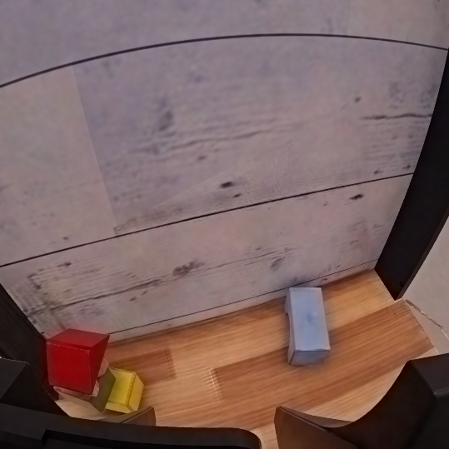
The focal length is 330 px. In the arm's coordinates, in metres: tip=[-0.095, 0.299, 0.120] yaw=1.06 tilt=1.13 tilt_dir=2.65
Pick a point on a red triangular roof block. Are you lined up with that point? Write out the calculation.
Red triangular roof block: at (76, 349)
Spot straight below the gripper: (218, 443)
Offset right in the image: about -0.074 m
Offset up in the image: about 0.030 m
Image right, in the arm's axes = (cos(yaw), sin(yaw)) = (cos(1.06), sin(1.06)) = (0.489, 0.872)
Image up, in the arm's axes = (-sin(yaw), cos(yaw)) = (-0.872, 0.489)
Move = offset right * image right + offset up * image up = -0.074 * (0.489, 0.872) + 0.030 * (-0.872, 0.489) = (-0.062, -0.050) m
New position = tip + move = (-0.095, 0.299) + (-0.062, -0.050) = (-0.157, 0.249) m
Length of the move = sqrt((-0.062)^2 + (-0.050)^2) = 0.080 m
Lined up (within 0.02 m)? 0.080 >= 0.02, so no
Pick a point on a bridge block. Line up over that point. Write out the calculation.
Bridge block: at (304, 338)
Spot straight below the gripper: (218, 443)
Offset right in the image: about 0.068 m
Offset up in the image: about 0.073 m
Image right, in the arm's axes = (cos(yaw), sin(yaw)) = (cos(1.06), sin(1.06)) = (0.489, 0.872)
Image up, in the arm's axes = (-sin(yaw), cos(yaw)) = (-0.872, 0.489)
Move = offset right * image right + offset up * image up = 0.068 * (0.489, 0.872) + 0.073 * (-0.872, 0.489) = (-0.030, 0.095) m
New position = tip + move = (-0.095, 0.299) + (-0.030, 0.095) = (-0.125, 0.394) m
Length of the move = sqrt((-0.030)^2 + 0.095^2) = 0.100 m
Lined up already (within 0.02 m)? 0.100 >= 0.02, so no
